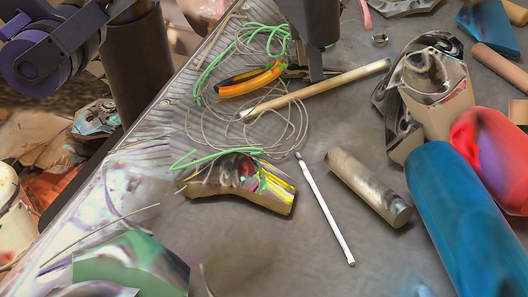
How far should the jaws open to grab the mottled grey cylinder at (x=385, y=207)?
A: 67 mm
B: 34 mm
B: 34 mm
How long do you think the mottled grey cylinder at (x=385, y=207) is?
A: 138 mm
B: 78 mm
A: 138 mm
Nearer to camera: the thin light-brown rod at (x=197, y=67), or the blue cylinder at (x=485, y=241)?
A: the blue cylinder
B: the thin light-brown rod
A: the blue cylinder
